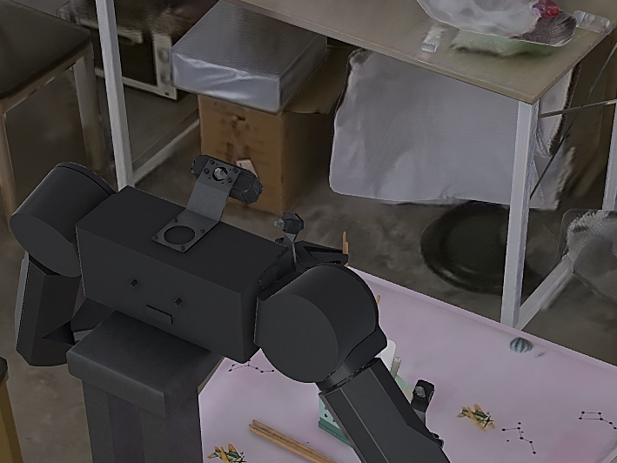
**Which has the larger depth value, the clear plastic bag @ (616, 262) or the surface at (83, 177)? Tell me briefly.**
The farther one is the clear plastic bag @ (616, 262).

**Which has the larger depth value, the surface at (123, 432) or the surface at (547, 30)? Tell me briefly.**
The farther one is the surface at (547, 30).

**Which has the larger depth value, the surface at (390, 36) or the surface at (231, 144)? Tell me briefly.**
The farther one is the surface at (231, 144).

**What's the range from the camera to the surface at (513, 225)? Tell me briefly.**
3.41 m from the camera.

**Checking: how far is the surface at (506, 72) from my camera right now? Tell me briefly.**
Looks like 3.19 m.

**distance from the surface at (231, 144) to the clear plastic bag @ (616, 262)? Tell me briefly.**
roughly 1.00 m

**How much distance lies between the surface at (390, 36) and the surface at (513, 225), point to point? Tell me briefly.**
Looks like 0.49 m.

